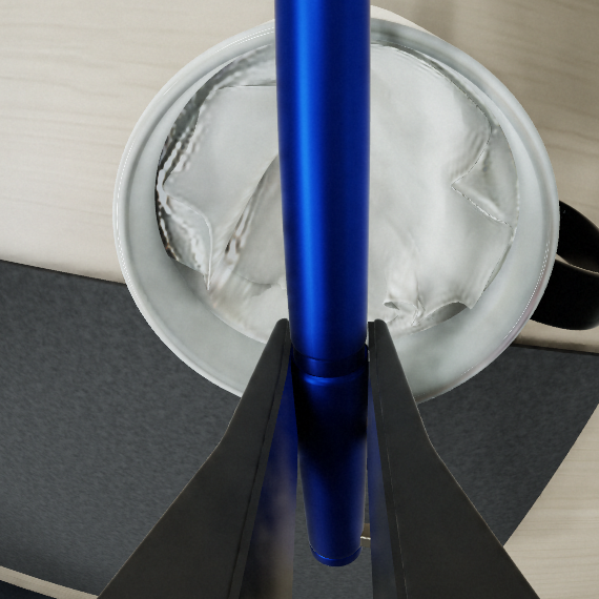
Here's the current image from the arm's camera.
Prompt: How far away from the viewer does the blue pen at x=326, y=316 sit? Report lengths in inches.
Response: About 3 in.

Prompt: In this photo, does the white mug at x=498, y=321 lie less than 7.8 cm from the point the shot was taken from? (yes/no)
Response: no

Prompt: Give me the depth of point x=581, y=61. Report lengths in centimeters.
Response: 15 cm or so.

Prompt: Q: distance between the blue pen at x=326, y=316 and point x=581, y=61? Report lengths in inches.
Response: 5 in or so.

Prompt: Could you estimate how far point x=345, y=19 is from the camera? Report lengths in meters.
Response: About 0.05 m from the camera.

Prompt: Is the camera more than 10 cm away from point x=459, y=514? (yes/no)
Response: no

